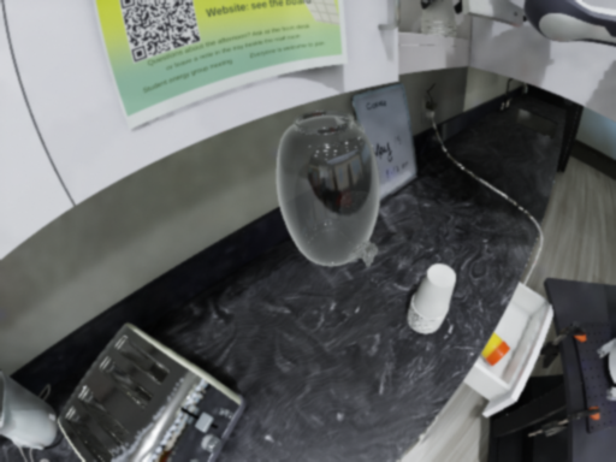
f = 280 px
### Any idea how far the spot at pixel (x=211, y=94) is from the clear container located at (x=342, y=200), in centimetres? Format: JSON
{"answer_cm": 35.9}

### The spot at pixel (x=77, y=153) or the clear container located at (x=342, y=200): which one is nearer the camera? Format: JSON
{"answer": "spot at pixel (x=77, y=153)"}

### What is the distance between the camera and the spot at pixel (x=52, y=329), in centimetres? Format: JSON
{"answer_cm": 42.2}

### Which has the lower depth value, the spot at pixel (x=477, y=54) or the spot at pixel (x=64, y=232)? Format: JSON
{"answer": "spot at pixel (x=64, y=232)"}

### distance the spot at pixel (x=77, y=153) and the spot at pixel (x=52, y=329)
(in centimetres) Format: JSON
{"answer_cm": 59.0}

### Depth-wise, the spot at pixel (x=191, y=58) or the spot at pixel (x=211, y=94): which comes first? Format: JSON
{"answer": "spot at pixel (x=191, y=58)"}

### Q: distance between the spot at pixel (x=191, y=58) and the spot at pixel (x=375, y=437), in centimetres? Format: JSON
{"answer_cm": 57.4}

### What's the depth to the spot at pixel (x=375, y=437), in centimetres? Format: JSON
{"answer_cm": 37.9}

